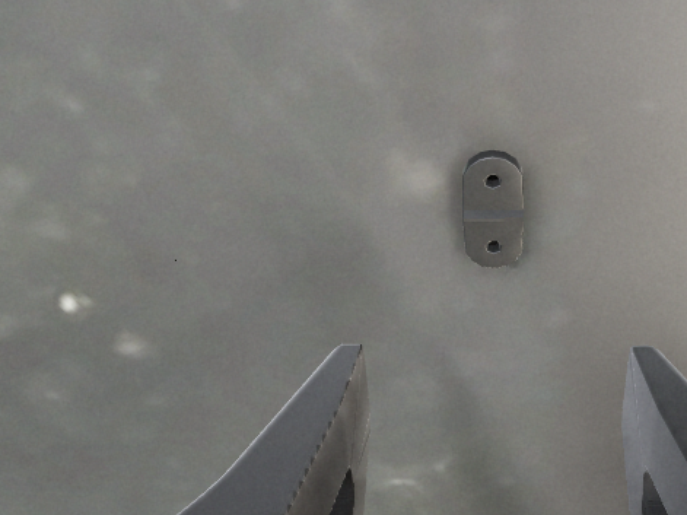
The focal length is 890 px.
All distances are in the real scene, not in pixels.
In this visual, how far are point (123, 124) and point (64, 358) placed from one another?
0.183 feet

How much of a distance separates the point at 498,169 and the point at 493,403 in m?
0.056

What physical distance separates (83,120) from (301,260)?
0.042 metres

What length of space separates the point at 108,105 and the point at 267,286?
1.66 inches

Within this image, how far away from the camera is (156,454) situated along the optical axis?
0.644 ft

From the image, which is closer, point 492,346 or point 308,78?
point 308,78

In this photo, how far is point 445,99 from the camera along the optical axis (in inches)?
5.40

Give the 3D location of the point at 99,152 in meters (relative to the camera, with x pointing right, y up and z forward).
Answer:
(-0.039, 0.018, 0.152)

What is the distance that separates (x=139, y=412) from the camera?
189mm

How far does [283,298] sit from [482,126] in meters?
0.051

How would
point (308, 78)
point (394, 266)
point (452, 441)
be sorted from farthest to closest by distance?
1. point (452, 441)
2. point (394, 266)
3. point (308, 78)

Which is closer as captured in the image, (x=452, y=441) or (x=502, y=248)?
(x=502, y=248)

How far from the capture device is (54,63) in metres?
0.143

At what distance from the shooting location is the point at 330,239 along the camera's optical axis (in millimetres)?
157

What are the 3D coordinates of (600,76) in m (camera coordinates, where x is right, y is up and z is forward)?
(0.039, 0.028, 0.131)

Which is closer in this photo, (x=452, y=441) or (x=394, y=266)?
(x=394, y=266)

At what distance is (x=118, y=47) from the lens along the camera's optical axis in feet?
0.459

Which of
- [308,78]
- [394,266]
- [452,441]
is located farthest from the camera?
[452,441]

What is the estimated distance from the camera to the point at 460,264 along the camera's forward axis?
0.156 meters

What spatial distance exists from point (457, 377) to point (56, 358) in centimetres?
7.7

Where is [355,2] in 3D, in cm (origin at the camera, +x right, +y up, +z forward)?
(0.2, 3.8, 13.0)

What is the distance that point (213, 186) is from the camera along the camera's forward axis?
0.153 meters

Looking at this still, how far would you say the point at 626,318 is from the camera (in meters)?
0.159
